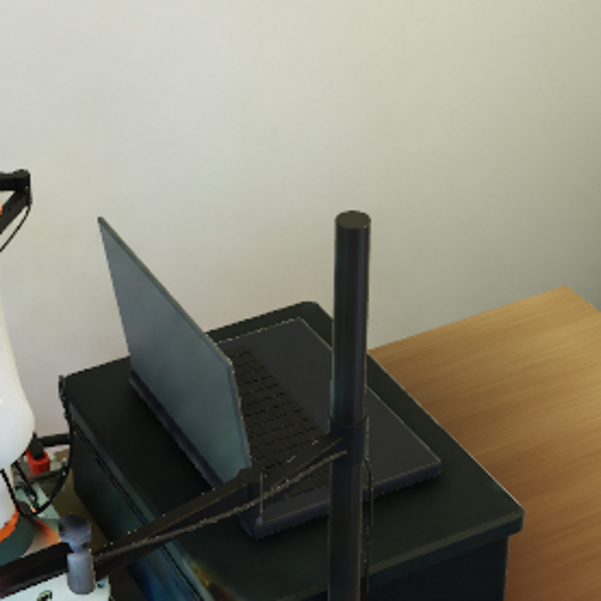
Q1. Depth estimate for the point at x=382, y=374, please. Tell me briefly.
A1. Close to 227 centimeters.

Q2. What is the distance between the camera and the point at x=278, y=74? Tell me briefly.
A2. Approximately 278 centimeters.

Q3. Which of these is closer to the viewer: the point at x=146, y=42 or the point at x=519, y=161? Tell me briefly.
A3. the point at x=146, y=42

